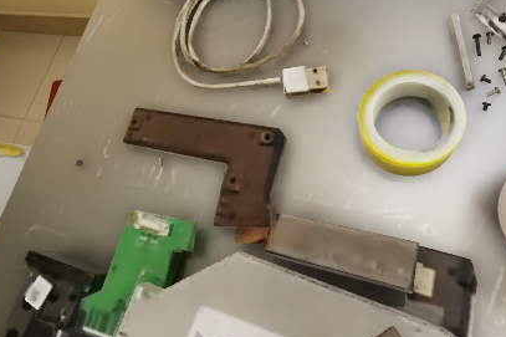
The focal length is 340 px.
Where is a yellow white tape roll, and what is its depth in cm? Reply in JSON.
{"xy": [441, 102], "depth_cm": 16.4}
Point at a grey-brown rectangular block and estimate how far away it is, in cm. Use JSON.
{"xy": [377, 264], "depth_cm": 13.9}
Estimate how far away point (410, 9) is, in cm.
20.6
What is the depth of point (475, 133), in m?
0.173
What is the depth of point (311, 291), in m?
0.142
